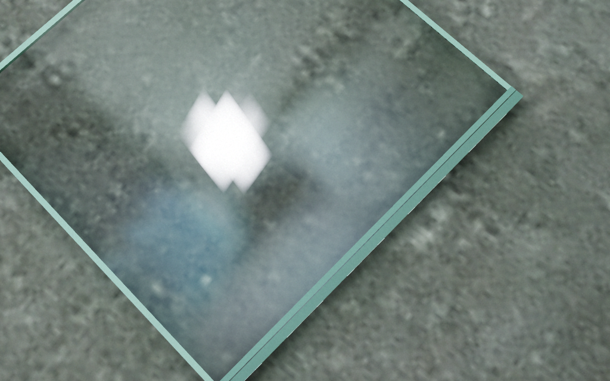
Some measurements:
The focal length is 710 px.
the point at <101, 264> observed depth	0.166 m.
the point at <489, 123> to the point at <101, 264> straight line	0.097 m.
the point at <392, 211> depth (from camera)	0.166 m.
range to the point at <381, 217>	0.166 m.
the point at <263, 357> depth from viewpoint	0.159 m.
